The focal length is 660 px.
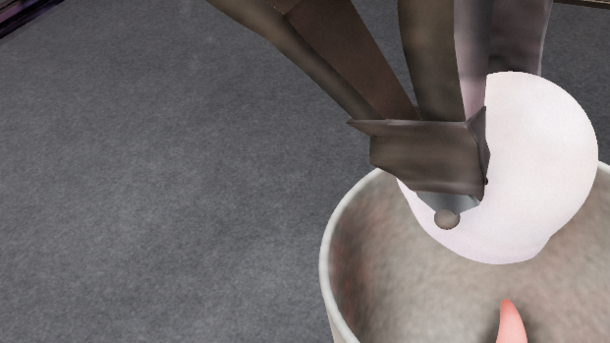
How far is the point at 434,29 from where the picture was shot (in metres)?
0.097

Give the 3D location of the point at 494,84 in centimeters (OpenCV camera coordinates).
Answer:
(4.4, -2.1, 15.3)

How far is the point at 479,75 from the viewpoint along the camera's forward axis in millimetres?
117

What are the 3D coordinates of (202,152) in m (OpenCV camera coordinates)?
(-0.063, -0.012, 0.406)

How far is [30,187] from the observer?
40.3 cm

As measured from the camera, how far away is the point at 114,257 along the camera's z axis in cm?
34.8

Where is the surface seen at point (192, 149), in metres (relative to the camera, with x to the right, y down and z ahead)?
(-0.071, -0.014, 0.409)

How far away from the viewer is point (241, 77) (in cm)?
46.6

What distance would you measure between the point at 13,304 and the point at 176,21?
0.290 m

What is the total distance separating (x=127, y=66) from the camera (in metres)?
0.500

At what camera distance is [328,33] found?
119 millimetres

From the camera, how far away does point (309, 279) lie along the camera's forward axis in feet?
1.048

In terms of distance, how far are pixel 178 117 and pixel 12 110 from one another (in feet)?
0.433

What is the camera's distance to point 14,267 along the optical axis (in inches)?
13.87
